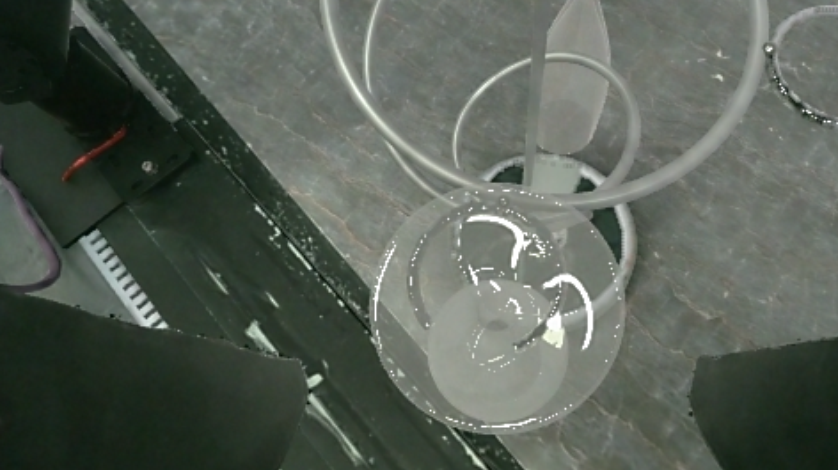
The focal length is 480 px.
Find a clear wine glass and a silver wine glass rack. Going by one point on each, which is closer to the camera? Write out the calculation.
Clear wine glass: pixel (494, 281), depth ≈ 13.9 cm
Silver wine glass rack: pixel (556, 176), depth ≈ 38.2 cm
Compare the depths: 13.9 < 38.2
Closer: clear wine glass
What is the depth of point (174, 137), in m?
0.422
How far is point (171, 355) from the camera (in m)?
0.064
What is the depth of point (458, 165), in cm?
26.3
